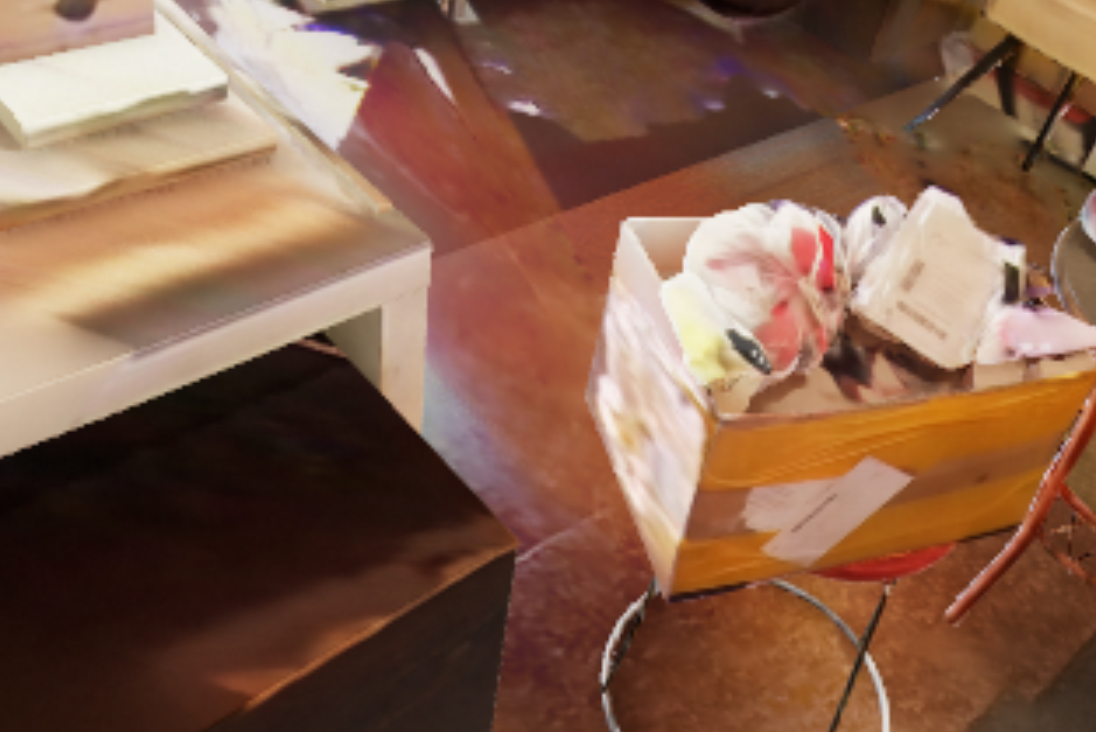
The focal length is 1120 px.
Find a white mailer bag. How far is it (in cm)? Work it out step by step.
Location: (936, 316)
Opposite edges: (889, 245), (990, 319)
Size in the image = sqrt((990 - 889)^2 + (319 - 245)^2) = 125 px
True size: about 11.3 cm
Depth = focal length * true size / size in the image = 1120 * 11.3 / 125 = 101.2 cm
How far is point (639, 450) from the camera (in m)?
1.002
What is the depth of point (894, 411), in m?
0.886
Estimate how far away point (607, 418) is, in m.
1.069
